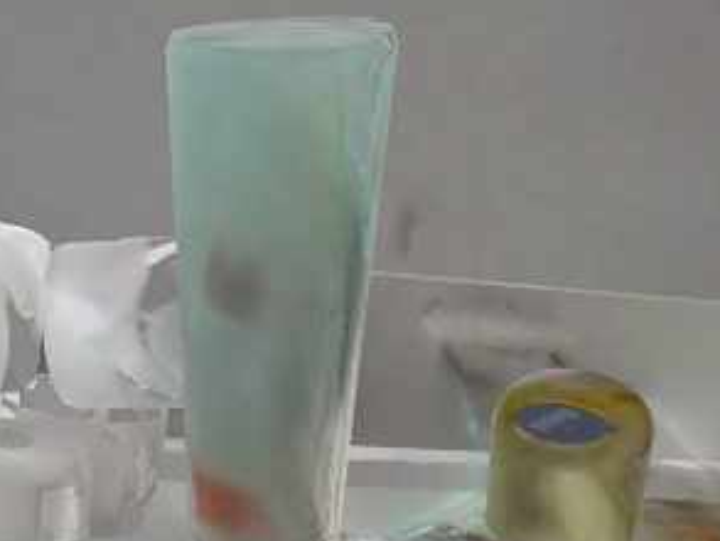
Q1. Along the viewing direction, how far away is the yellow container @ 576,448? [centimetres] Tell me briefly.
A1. 45.2cm.

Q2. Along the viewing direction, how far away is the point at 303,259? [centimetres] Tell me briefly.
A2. 38.8cm.

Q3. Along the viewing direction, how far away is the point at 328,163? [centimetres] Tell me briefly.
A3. 38.1cm.

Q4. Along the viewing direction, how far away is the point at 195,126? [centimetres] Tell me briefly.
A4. 38.4cm.

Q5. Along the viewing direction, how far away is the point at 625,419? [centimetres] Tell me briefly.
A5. 46.0cm.

